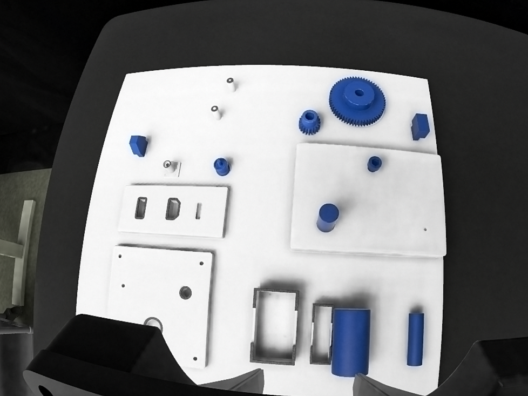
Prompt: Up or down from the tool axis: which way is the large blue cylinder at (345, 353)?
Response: For pointing at the large blue cylinder at (345, 353), the required vertical shift in the gripper's own frame is down.

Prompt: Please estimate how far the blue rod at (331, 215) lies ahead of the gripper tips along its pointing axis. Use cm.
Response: Approximately 14 centimeters.

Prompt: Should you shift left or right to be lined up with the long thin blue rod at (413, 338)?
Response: It's right for the long thin blue rod at (413, 338).

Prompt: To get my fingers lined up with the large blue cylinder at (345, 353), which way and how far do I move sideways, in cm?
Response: Something like 3 centimeters right.

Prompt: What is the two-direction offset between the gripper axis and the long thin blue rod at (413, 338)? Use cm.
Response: Aligning the claw with the long thin blue rod at (413, 338) in gripper coordinates takes 9 centimeters right and 8 centimeters down.

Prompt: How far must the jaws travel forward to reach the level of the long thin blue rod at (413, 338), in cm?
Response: It's 11 centimeters.

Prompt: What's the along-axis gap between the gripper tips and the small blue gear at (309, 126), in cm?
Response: The small blue gear at (309, 126) is 23 centimeters ahead.

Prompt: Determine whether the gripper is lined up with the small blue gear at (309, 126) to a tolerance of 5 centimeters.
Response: no

